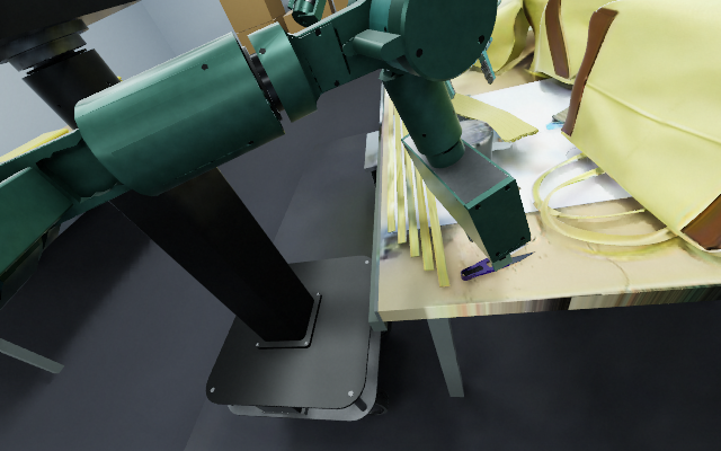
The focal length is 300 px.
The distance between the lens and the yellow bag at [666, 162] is 37.4 cm.
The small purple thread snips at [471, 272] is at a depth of 42.8 cm.
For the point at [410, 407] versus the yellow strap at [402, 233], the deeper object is the point at [410, 407].
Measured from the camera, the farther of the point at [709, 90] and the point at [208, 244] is the point at [208, 244].
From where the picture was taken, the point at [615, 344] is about 95.7 cm away.
